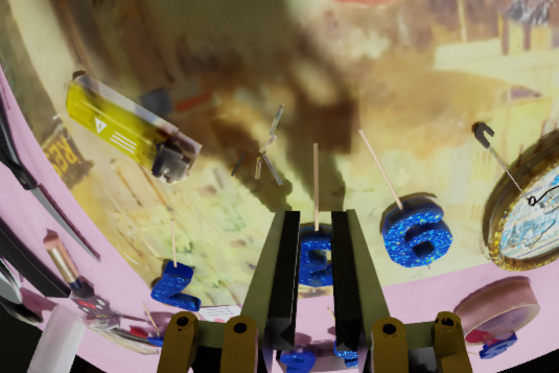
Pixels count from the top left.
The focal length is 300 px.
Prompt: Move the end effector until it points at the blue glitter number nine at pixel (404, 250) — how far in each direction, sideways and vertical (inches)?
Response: Right 2.1 in, down 1.0 in.

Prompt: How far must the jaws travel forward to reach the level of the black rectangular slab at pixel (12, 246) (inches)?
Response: Approx. 0.8 in.

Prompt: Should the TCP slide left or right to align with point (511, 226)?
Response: Right.

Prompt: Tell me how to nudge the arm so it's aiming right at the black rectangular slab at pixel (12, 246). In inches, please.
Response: Left 12.8 in, down 2.2 in.

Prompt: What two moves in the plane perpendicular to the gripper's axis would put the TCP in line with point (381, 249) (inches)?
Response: Right 1.7 in, down 1.3 in.

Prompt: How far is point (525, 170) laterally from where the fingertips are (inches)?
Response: Right 4.8 in.

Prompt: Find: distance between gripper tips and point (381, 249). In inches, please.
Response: Approx. 2.4 in.

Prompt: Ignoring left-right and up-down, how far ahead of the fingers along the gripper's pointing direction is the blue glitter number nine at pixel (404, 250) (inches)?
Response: Approx. 0.5 in.

